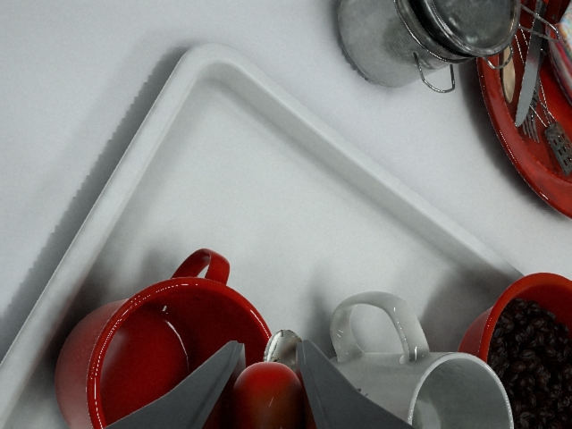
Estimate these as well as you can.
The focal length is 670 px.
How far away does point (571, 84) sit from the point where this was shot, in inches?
~24.0 in
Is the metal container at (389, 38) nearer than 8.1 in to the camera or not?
No
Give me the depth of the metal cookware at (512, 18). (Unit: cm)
~46.1 cm
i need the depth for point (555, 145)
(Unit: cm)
~60.8 cm
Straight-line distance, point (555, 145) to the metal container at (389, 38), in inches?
~9.5 in
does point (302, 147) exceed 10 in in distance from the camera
Yes
